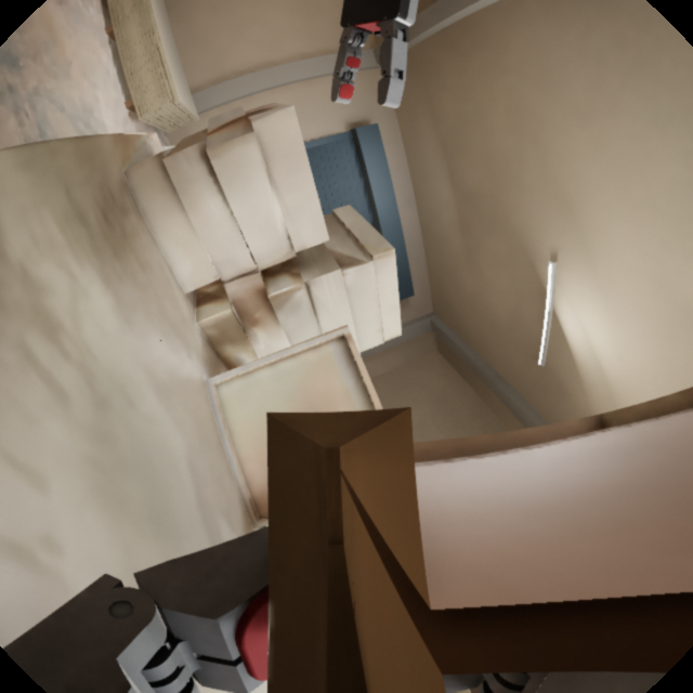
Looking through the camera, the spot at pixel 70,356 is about 0.151m away.
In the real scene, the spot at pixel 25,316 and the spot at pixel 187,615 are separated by 0.185m, point to point.
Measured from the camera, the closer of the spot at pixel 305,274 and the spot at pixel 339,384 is the spot at pixel 339,384.
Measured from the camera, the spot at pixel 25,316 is 0.115m away.
